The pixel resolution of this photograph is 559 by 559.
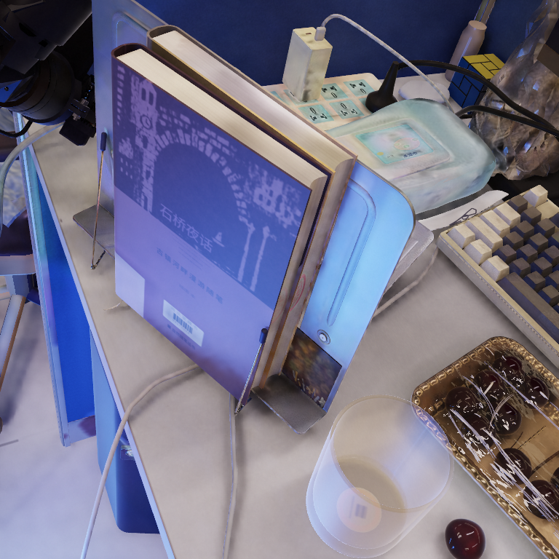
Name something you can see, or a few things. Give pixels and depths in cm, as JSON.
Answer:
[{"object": "book", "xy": [205, 225], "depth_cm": 39.0}, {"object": "bookend", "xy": [331, 327], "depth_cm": 43.0}, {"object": "white cable", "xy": [107, 466], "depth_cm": 47.3}, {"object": "clear cup", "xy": [403, 451], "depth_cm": 45.4}, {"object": "cherry", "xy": [465, 531], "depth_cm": 44.2}]

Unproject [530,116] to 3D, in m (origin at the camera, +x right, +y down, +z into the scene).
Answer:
(0.253, -0.164, 0.653)

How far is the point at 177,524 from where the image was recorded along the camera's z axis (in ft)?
1.426

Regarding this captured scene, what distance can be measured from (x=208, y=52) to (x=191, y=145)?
6.7cm

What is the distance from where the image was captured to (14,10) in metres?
0.445

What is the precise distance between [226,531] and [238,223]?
21.0 cm

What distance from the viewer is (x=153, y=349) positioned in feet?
1.715

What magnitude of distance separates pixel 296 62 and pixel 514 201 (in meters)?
0.280

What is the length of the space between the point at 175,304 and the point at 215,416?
94 millimetres

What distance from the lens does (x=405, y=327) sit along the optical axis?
587 millimetres

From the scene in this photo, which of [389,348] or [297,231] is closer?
[297,231]

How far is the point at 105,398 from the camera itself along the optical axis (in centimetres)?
90.0

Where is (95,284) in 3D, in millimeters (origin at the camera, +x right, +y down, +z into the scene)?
(-158, 5, 555)

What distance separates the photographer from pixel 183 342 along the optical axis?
1.603 feet

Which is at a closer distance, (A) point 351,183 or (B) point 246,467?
(A) point 351,183

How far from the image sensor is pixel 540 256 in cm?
62.9

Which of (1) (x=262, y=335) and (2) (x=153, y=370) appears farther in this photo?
(2) (x=153, y=370)

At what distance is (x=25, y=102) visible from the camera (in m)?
0.511
